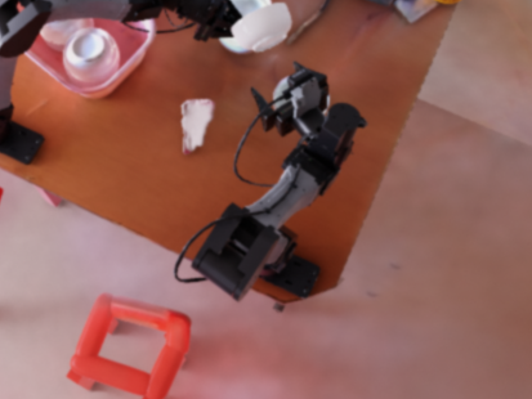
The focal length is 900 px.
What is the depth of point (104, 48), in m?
1.818
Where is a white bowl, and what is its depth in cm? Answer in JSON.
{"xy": [256, 34], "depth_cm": 163.5}
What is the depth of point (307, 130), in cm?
157.9
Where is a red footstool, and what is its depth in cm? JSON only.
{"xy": [162, 376], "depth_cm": 218.9}
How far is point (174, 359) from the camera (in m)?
2.204
